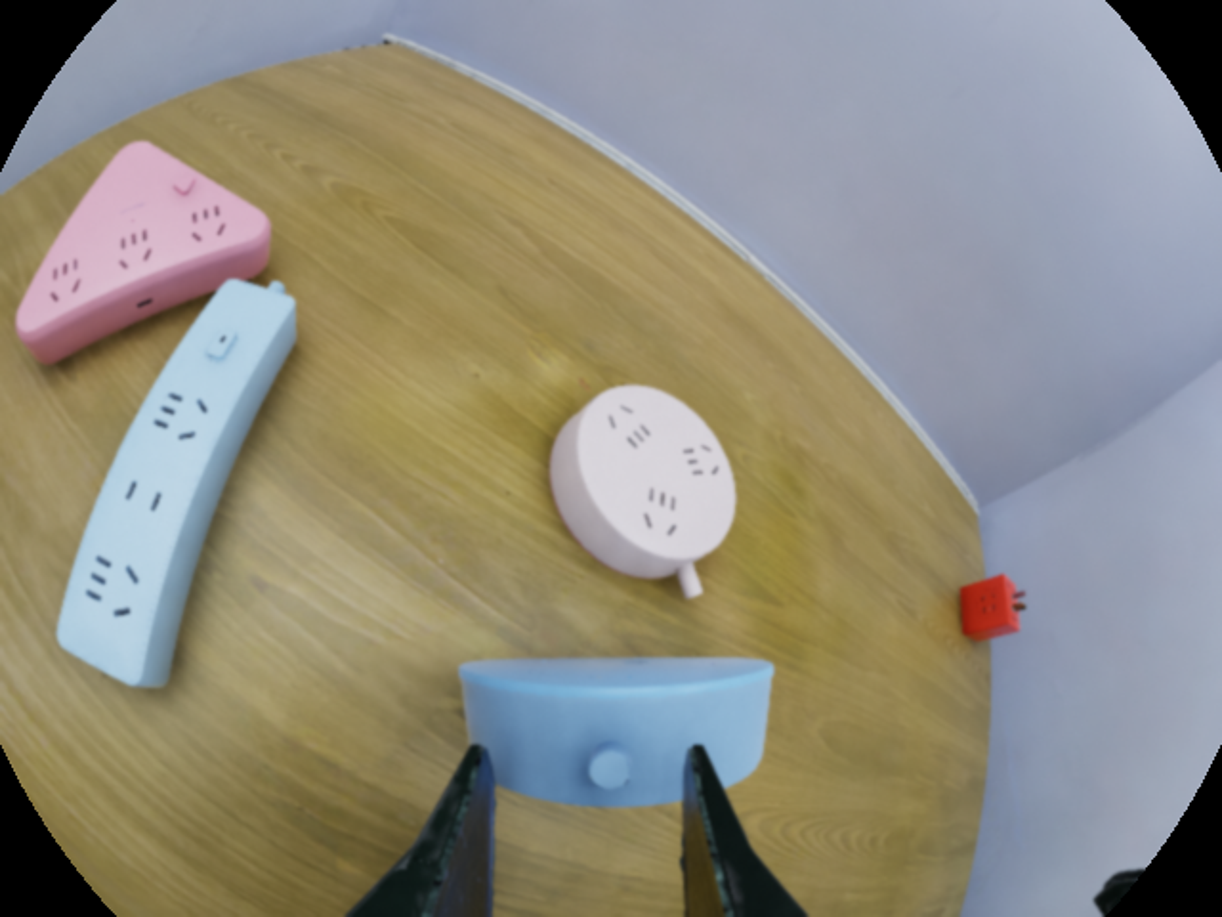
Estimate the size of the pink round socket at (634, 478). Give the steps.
Physical size ≈ 10.2 cm
Opposite edges: (554, 444), (732, 521)
Size in pixels = sqrt((732 - 554)^2 + (521 - 444)^2) = 194 px
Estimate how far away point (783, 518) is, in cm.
31.1
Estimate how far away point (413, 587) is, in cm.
17.4
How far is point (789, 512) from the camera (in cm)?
31.7
